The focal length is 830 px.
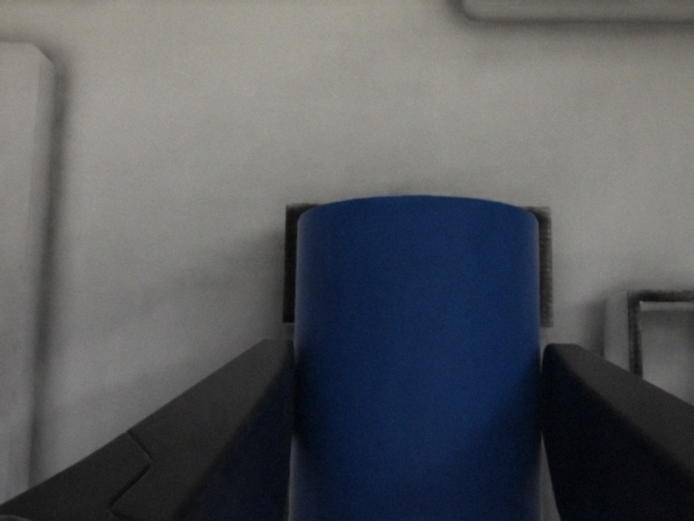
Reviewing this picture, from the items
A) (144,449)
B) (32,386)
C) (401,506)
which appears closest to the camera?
(144,449)

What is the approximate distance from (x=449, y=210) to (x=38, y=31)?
91mm

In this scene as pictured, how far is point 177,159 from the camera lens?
0.480 feet

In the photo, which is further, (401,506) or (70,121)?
(70,121)

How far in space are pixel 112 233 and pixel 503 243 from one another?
73 millimetres

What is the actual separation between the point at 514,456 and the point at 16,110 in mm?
97

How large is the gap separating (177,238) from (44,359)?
30 millimetres

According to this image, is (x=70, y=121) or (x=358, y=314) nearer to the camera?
(x=358, y=314)

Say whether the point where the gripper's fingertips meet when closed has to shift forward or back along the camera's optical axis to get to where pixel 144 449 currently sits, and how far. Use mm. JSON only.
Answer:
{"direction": "back", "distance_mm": 38}

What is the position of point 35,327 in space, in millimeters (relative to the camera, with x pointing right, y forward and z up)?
(-52, 140, -11)

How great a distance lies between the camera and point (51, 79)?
145mm

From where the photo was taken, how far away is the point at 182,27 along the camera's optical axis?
0.15 meters

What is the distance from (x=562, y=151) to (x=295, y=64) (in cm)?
5.0

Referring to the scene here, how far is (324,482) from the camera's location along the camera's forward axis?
0.10m

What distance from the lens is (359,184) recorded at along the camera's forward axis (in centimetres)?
14.5

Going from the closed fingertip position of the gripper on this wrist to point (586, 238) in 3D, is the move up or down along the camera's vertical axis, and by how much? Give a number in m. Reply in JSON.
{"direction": "up", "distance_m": 0.020}

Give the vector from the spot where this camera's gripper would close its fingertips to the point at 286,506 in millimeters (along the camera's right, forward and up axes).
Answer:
(-17, 8, -20)

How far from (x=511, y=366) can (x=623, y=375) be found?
13 millimetres

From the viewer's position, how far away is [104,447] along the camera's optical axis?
0.241 feet

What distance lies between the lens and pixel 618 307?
0.13m

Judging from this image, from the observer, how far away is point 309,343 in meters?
0.11

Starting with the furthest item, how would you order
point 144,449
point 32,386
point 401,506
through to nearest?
point 32,386
point 401,506
point 144,449

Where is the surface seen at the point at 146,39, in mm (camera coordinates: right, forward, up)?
(-36, 150, 40)

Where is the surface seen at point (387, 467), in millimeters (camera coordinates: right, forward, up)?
(5, 97, -24)

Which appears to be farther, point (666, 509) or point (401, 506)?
point (401, 506)

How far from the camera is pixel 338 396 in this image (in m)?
0.10

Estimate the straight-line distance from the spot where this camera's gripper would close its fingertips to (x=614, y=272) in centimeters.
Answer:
5.1
